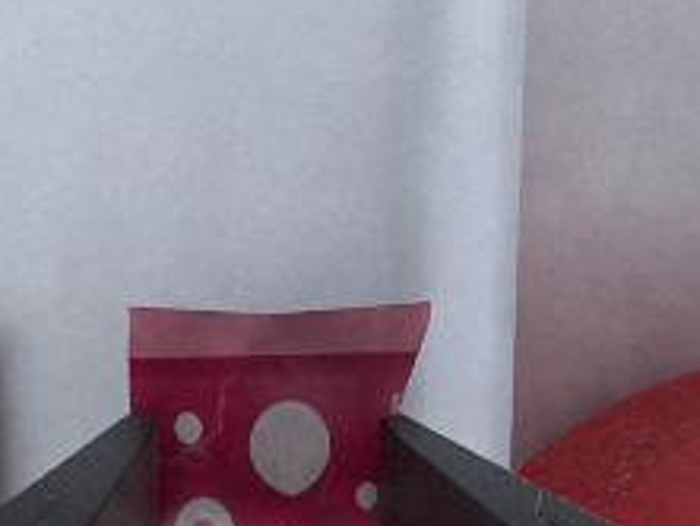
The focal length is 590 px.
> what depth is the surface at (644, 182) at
approximately 26.7 centimeters
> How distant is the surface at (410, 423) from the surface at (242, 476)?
approximately 2.9 centimeters
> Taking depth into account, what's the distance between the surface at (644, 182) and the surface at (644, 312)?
approximately 5.1 centimeters
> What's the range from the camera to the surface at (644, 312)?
approximately 27.0 centimeters
